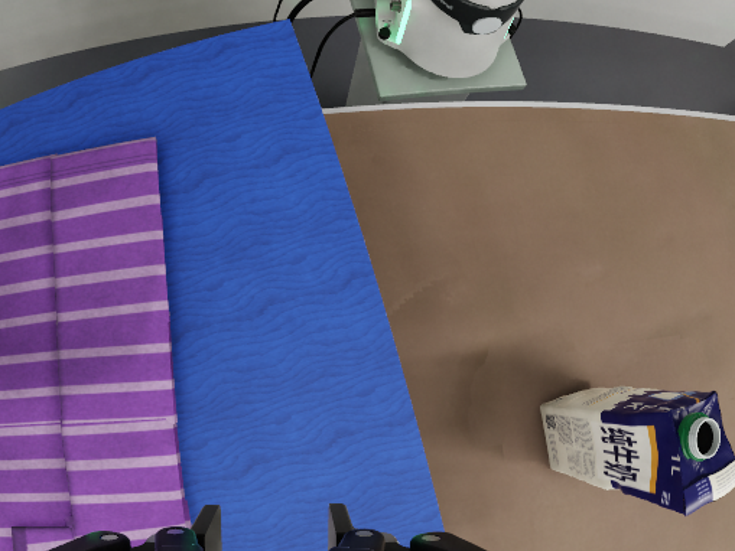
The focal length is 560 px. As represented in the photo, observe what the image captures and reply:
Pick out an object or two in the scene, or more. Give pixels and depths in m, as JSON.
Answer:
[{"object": "board", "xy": [332, 388], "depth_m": 0.392}]

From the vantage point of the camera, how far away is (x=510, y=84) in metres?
0.715

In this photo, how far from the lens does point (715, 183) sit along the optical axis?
0.603m

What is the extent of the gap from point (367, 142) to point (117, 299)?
28.4 centimetres

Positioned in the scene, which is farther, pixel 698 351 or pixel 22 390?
pixel 698 351

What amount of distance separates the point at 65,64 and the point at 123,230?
120.0cm

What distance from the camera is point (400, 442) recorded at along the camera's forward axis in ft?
1.290

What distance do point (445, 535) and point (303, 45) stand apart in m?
1.400

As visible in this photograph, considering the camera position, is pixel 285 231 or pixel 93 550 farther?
pixel 285 231

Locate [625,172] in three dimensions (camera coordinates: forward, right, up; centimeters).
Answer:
(57.9, 29.3, 12.1)

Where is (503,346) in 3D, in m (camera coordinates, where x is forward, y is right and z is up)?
(0.524, 0.132, -0.067)

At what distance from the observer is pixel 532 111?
571 millimetres

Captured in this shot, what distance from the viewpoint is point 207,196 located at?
400mm

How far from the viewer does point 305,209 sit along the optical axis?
0.409 metres

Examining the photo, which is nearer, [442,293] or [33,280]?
[33,280]

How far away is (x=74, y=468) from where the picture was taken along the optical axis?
34.4 centimetres

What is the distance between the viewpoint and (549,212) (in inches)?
21.82

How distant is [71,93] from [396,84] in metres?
0.413
